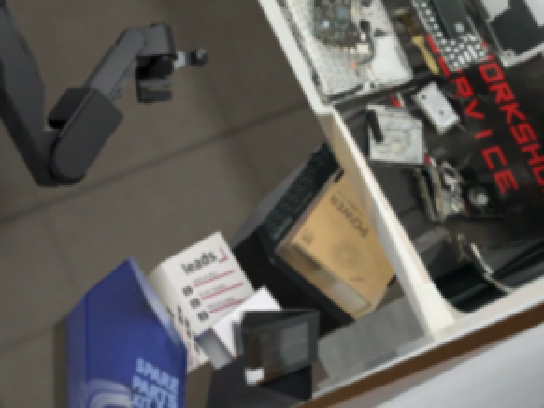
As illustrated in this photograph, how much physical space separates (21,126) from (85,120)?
0.116 meters

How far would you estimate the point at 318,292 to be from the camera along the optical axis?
3.115 meters

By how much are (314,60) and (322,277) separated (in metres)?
0.493

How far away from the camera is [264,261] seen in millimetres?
3191

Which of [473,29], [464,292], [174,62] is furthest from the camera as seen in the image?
[473,29]

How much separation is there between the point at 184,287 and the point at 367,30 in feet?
2.428

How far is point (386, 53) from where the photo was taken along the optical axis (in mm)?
3031

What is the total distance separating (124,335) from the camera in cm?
316.8

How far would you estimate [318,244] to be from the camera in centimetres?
301.7

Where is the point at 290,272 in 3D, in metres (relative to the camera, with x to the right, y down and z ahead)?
(0.043, 0.159, 3.127)

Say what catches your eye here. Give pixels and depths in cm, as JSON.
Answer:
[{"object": "blue packet", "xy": [116, 369], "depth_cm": 314.0}, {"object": "silver hard drive", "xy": [440, 115], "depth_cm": 303.5}, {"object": "silver laptop chassis", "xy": [367, 79], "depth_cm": 299.5}]

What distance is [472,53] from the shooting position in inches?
122.83

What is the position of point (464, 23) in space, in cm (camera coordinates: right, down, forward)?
(45.0, -42.2, 312.1)

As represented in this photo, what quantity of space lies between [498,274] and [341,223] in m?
0.367

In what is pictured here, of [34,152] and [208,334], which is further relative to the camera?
[208,334]

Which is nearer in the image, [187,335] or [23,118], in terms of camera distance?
[23,118]

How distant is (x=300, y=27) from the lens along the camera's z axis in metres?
2.978

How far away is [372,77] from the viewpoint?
9.848 feet
